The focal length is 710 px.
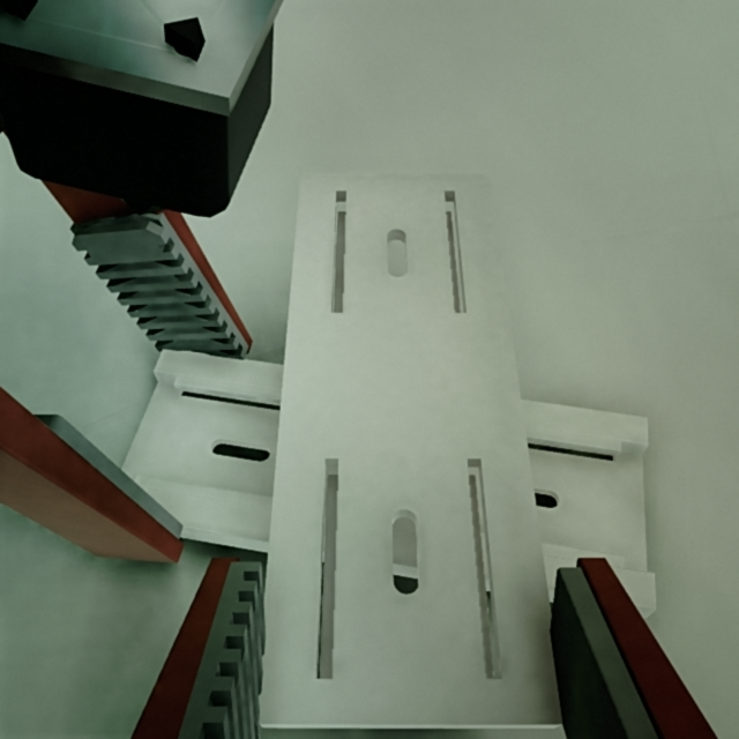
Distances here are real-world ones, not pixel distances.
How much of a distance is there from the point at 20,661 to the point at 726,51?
0.28m

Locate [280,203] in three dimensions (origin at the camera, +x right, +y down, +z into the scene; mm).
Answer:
(-25, -47, 201)

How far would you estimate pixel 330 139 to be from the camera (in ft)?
0.71

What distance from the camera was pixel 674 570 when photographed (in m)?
0.14

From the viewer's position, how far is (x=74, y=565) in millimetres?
141

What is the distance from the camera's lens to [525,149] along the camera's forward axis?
215 mm

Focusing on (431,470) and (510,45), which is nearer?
(431,470)

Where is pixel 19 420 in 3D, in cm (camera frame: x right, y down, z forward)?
(-4.8, 0.7, 9.8)

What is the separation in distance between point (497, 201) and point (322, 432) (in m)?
0.11

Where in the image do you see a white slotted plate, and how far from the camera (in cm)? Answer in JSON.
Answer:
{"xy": [401, 365], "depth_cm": 12.4}

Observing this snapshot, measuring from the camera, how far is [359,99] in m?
0.23

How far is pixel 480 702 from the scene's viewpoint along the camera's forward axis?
93 millimetres

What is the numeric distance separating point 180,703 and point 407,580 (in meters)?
0.07

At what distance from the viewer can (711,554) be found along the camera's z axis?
0.14 m

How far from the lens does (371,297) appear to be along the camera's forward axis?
13.3 cm

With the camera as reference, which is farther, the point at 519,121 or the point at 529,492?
the point at 519,121

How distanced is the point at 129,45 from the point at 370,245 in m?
0.08

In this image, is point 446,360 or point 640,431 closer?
point 446,360
